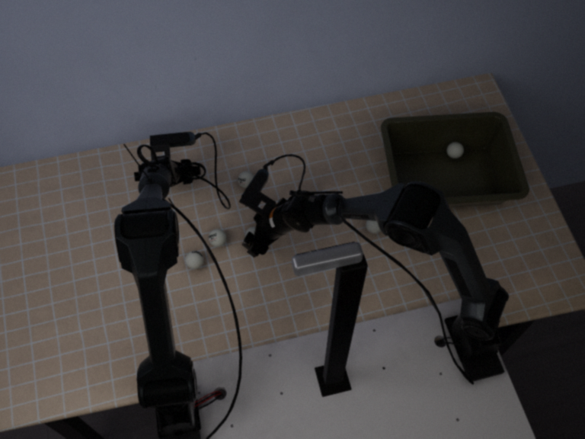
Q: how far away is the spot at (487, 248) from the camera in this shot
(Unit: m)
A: 1.42 m
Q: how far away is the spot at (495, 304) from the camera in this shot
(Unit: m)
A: 1.16 m
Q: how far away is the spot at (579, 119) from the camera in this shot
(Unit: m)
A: 2.01 m
